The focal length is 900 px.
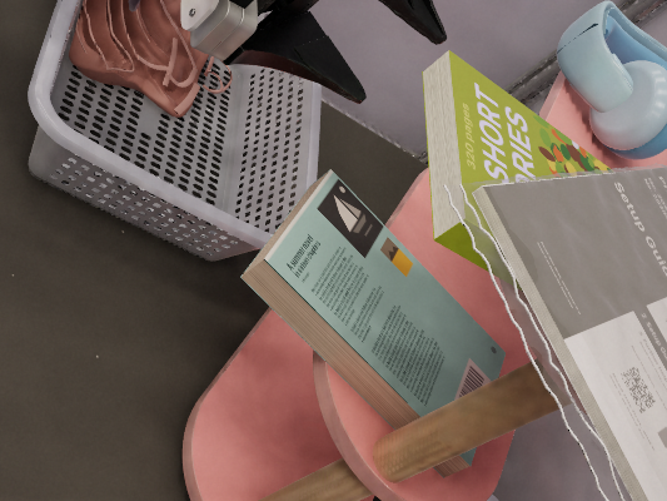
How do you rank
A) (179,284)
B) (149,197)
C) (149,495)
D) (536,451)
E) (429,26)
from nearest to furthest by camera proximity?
(429,26) < (149,495) < (149,197) < (179,284) < (536,451)

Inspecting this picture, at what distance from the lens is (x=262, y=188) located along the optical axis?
87.7cm

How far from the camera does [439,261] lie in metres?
0.76

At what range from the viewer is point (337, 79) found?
679mm

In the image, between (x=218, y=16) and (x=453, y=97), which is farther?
(x=218, y=16)

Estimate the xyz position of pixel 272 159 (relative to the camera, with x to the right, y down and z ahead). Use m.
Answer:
(-0.061, -0.091, 0.895)

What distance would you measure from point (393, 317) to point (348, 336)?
0.179 ft

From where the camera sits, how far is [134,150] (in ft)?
2.79

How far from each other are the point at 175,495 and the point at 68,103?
1.219ft

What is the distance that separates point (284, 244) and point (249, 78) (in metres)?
0.45

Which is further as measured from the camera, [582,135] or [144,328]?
[144,328]

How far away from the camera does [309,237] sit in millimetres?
618

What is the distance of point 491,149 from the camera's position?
49.4cm

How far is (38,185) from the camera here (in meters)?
0.77

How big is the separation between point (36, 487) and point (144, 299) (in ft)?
0.64

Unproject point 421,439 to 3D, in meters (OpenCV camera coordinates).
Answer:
(0.055, 0.119, 0.564)

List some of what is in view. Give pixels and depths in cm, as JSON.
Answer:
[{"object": "grey basket", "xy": [45, 157], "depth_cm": 72.7}, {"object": "pale teal book", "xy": [351, 252], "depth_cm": 64.0}]

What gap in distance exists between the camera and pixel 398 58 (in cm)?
114.8
